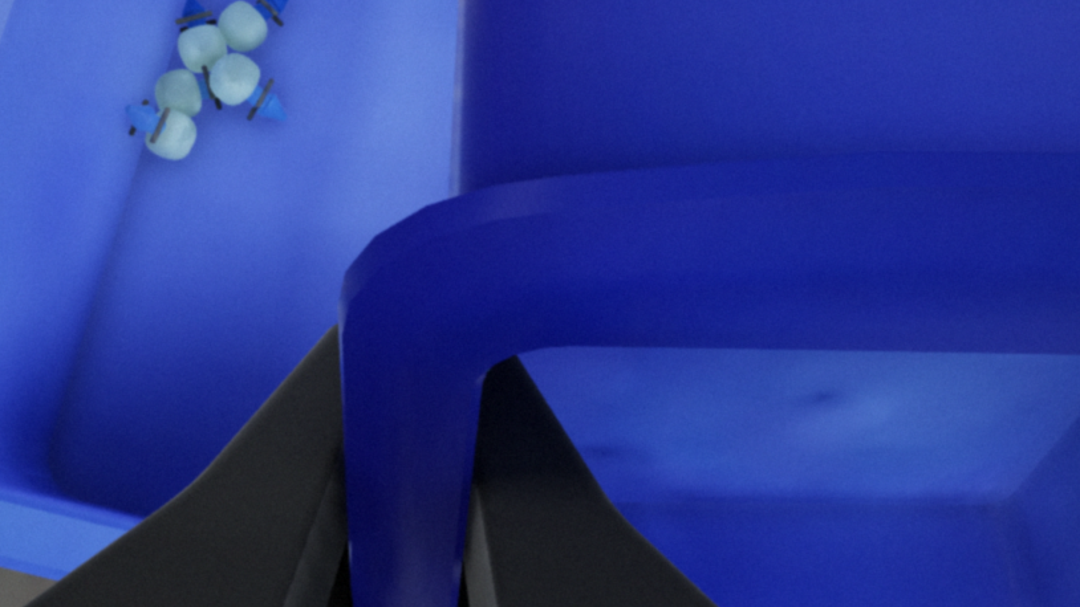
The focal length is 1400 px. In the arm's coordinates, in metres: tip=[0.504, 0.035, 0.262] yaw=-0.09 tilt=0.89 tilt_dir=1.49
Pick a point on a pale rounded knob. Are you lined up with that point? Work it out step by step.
Pale rounded knob: at (175, 89)
Where the gripper would land if it went straight down: (427, 557)
Gap right in the image ≈ -0.073 m
Gap up in the image ≈ 0.117 m
Image right, in the arm's axes = (cos(yaw), sin(yaw)) = (cos(-0.09), sin(-0.09)) = (0.996, -0.090)
Image up, in the arm's axes = (-sin(yaw), cos(yaw)) = (0.090, 0.996)
Move = gap right · image right + gap up · image up = -0.073 · (0.996, -0.090) + 0.117 · (0.090, 0.996) = (-0.062, 0.123) m
New position = tip + move = (0.504, 0.035) + (-0.062, 0.123) = (0.442, 0.158) m
Length of the move = √((-0.062)² + 0.123²) = 0.138 m
Lined up (within 0.02 m)? 0.138 ≥ 0.02, so no
